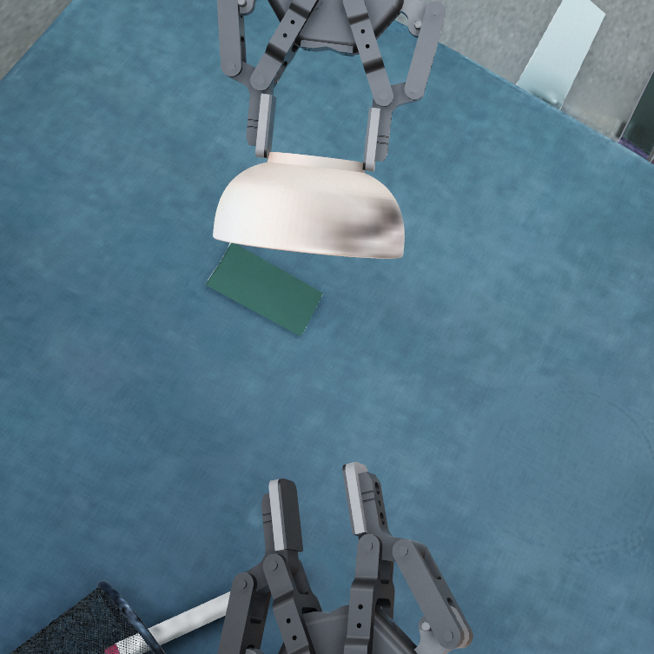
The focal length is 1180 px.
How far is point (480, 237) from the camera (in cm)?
103.8
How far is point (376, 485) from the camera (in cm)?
62.2
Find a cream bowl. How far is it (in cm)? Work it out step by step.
Location: (293, 205)
Edges: (222, 194), (402, 214)
Apparent size = √((402 − 222)² + (214 − 194)²) = 181 px
Actual size ≈ 10.7 cm
Depth = focal length × actual size ÷ apparent size = 1180 × 10.7 ÷ 181 = 69.8 cm
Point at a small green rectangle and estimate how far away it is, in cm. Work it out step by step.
Location: (265, 291)
Edges: (219, 263), (312, 313)
Apparent size = √((312 − 219)² + (313 − 263)²) = 106 px
Actual size ≈ 8.6 cm
Depth = focal length × actual size ÷ apparent size = 1180 × 8.6 ÷ 106 = 95.7 cm
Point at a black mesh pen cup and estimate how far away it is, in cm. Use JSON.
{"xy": [117, 600], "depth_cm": 75.9}
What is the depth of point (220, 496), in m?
0.88
